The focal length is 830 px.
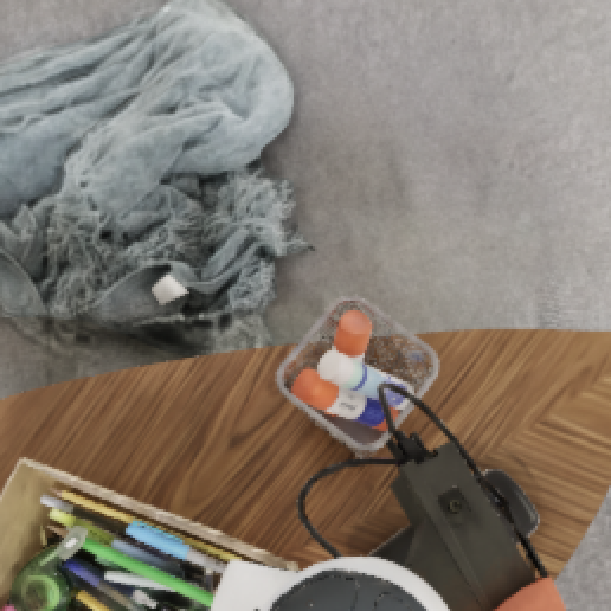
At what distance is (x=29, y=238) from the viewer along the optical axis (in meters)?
1.281

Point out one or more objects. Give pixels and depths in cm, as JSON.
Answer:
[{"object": "mesh cup", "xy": [363, 439], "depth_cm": 70.8}, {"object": "blue gray cloth", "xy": [174, 228], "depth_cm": 125.1}]

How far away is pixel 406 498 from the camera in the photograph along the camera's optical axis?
18.14 inches

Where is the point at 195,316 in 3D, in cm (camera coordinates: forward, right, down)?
(121.4, -15.8, 2.1)

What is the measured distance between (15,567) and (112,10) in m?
1.048

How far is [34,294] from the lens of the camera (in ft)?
4.109

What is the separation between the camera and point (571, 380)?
715 mm

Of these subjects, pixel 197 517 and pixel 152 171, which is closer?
pixel 197 517

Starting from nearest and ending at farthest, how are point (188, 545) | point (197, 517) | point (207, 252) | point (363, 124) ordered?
point (188, 545)
point (197, 517)
point (207, 252)
point (363, 124)

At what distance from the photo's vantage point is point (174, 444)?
727mm

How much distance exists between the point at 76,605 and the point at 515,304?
800mm

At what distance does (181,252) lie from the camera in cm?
123.4

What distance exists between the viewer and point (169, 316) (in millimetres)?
1213

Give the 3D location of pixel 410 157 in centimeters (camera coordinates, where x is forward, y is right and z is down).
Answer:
(131.0, 16.3, -21.9)

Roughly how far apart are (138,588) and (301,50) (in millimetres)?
982

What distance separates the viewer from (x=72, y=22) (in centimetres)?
144.7

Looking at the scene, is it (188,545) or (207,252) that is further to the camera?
(207,252)

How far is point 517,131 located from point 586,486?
2.516ft
